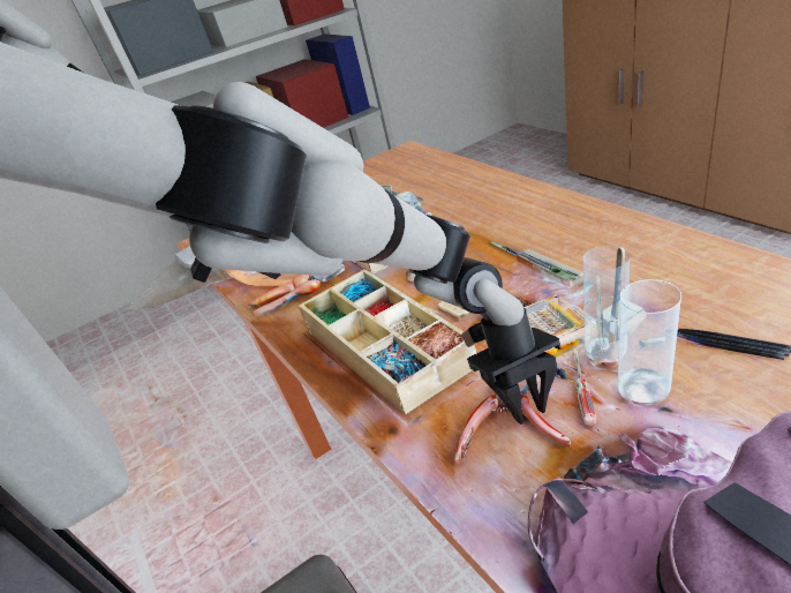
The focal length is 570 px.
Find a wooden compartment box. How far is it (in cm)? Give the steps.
Location: (362, 324)
Edge pixels: (355, 372), (416, 301)
Size in the image = √((416 − 355)² + (372 − 301)²) = 94 px
Physical size ≈ 14.8 cm
Depth = focal length × physical size / size in the image = 570 × 14.8 / 94 = 89.7 cm
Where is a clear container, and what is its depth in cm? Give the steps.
Location: (643, 335)
Edge pixels: (645, 404), (651, 279)
Size in the image = √((651 − 645)² + (404 − 279)²) = 125 px
Physical size ≈ 15.9 cm
Depth = focal length × physical size / size in the image = 570 × 15.9 / 125 = 72.5 cm
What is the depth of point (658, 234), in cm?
104.0
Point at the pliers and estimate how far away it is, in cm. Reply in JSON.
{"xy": [309, 283], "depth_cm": 108.6}
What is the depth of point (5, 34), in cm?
73.5
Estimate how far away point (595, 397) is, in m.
0.765
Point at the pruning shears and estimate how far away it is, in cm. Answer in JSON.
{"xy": [486, 404], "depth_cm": 77.1}
